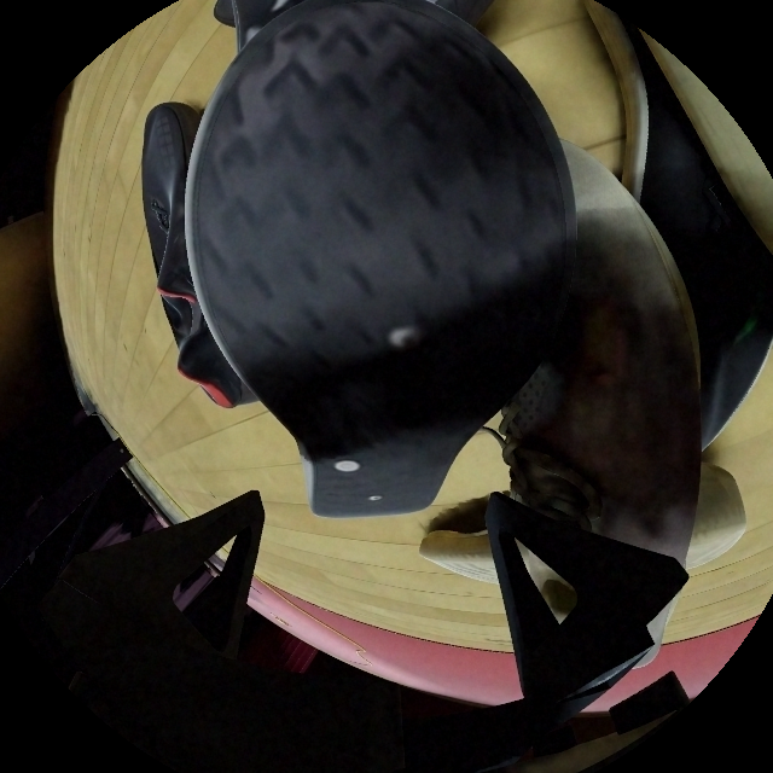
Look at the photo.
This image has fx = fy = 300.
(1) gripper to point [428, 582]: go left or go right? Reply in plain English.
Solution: With the gripper as reference, point [428, 582] sits to the right.
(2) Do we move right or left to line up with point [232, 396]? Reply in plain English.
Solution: Relative to my fingers, point [232, 396] is on my left.
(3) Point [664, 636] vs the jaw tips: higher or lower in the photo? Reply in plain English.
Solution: In the photo, point [664, 636] appears lower than the jaw tips.
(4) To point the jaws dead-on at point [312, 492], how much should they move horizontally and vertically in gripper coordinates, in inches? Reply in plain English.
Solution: The sideways and vertical offset from the gripper's axis to point [312, 492] is 1.4 in to the left and 1.0 in down.
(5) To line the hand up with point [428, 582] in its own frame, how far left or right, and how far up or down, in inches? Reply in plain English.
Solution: To center point [428, 582] on the tool axis, the gripper moves 2.4 in to the right and 10.2 in down.
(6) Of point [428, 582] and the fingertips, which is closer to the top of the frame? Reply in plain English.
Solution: The fingertips are closer to the top edge than point [428, 582].
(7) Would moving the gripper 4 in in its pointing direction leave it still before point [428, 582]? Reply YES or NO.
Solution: YES
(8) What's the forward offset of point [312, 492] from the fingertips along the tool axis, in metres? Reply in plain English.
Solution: The axial distance from the jaws to point [312, 492] is 0.041 m.
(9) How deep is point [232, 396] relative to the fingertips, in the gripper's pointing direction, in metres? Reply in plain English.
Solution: Along where the gripper points, the separation between its tips and point [232, 396] is 0.114 m.
